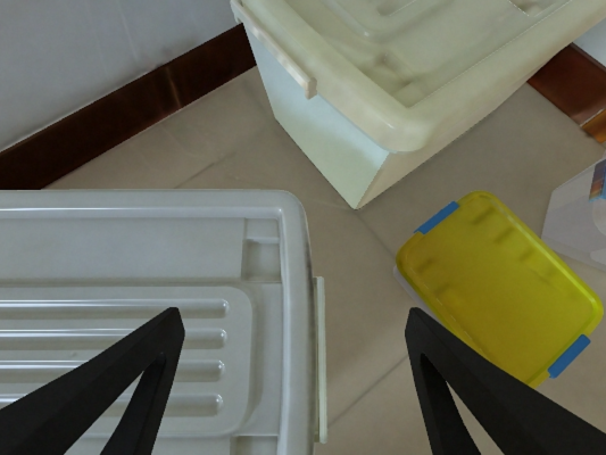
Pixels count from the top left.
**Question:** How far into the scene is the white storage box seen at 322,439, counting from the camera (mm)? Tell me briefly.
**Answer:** Roughly 288 mm.

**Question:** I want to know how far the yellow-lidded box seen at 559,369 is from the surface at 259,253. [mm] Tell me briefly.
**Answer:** roughly 462 mm

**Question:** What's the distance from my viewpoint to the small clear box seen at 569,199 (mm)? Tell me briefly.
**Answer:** About 610 mm.

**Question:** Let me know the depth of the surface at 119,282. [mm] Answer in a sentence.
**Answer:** Its depth is about 345 mm.

